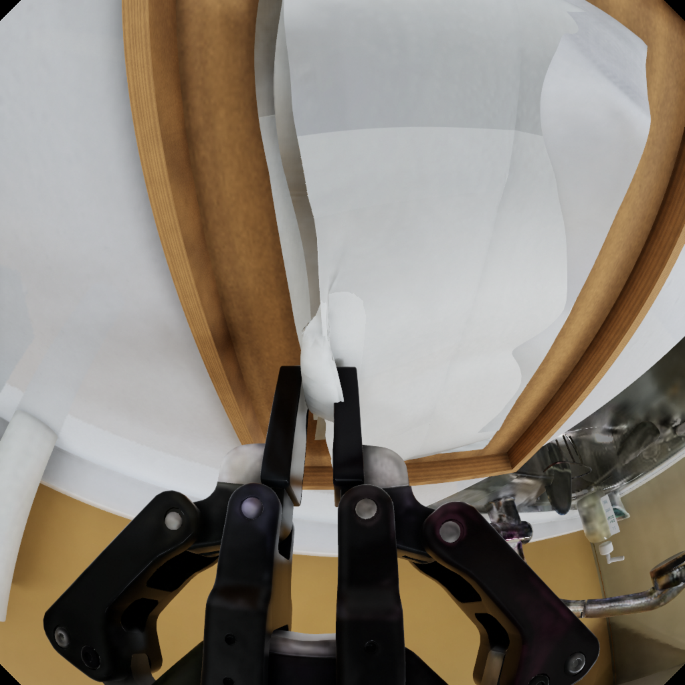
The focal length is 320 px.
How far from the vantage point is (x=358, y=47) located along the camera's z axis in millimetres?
41

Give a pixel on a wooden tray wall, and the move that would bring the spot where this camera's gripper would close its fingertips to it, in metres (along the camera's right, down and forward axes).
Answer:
[166, 175], offset (-0.041, -0.059, -0.031)

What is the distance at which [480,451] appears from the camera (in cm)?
23.5

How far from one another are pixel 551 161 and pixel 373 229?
6.2cm

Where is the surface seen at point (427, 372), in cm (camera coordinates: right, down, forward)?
(3.5, 1.2, 13.1)

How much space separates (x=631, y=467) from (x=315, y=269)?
111.4cm

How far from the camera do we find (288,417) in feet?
0.265

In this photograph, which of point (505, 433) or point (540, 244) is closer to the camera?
point (540, 244)

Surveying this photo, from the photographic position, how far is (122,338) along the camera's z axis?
147 mm

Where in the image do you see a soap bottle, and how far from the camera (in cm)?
[597, 522], 52.7 cm

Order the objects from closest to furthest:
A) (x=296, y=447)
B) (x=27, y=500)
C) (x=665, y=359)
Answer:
(x=296, y=447) → (x=27, y=500) → (x=665, y=359)

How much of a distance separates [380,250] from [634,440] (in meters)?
1.074

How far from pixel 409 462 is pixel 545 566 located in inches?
29.14

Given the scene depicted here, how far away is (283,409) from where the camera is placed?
0.083 metres

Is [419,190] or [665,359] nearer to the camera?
[419,190]

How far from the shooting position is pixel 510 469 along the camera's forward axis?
23.1cm

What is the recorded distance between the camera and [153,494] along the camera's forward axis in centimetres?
30.6

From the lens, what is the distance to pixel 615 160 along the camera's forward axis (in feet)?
0.216

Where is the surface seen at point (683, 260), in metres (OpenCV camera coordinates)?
(0.209, -0.050, 0.114)

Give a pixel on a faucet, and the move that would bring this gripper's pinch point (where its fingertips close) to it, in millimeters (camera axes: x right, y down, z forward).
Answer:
[580, 606], offset (337, 353, 151)
